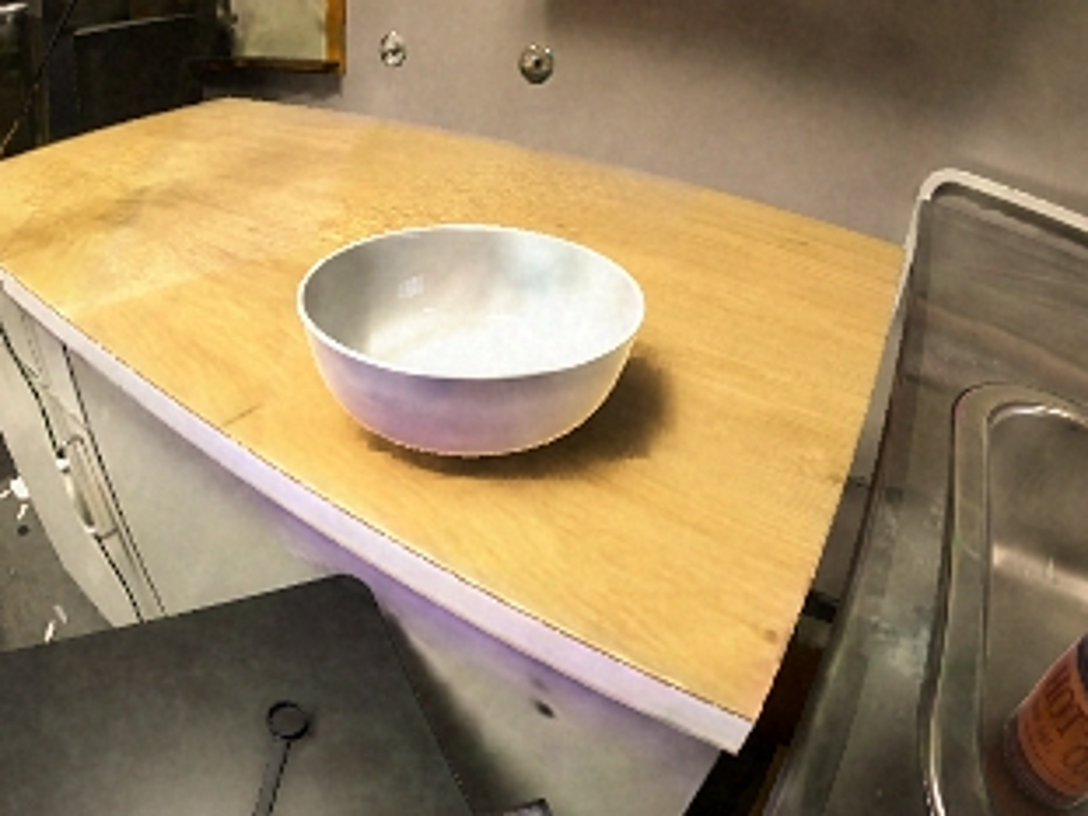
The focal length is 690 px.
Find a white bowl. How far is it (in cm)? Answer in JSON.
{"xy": [526, 351], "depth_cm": 40.7}
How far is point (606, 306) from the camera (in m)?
0.388
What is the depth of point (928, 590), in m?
0.288
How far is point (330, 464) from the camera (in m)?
0.316
